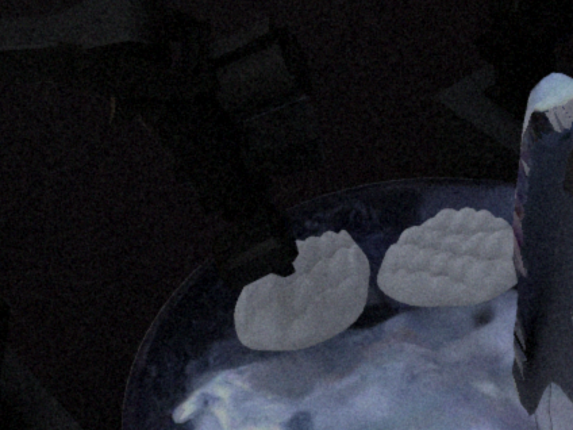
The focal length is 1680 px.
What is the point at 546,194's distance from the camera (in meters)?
1.13

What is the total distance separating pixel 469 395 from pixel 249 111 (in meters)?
0.33

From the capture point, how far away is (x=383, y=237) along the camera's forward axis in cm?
158.2

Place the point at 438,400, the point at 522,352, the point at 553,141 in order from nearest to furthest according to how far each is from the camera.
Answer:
1. the point at 553,141
2. the point at 522,352
3. the point at 438,400

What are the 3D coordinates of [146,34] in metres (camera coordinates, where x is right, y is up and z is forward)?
(-0.101, 0.130, 1.212)

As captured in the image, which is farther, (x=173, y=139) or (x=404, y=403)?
(x=404, y=403)

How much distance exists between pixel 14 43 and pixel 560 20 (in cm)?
65.1

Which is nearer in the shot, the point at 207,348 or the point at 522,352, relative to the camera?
the point at 522,352

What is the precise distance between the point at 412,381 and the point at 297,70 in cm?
32.0

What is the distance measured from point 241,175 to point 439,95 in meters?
0.54

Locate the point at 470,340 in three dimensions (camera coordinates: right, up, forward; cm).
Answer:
(16.0, -10.8, 145.4)

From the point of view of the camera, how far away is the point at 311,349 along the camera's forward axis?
1475 mm

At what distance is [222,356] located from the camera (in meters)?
1.49

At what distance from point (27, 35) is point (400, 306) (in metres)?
0.46

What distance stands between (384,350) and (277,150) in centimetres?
24.7

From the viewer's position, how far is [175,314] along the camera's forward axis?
1.52m

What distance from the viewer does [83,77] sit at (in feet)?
4.03

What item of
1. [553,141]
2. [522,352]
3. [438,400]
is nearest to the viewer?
[553,141]

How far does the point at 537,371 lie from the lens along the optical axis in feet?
4.06

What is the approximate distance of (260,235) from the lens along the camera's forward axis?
128.1 cm

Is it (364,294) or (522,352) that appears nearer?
(522,352)

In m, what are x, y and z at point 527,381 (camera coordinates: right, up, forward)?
(0.178, -0.123, 1.236)

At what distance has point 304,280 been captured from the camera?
59.29 inches
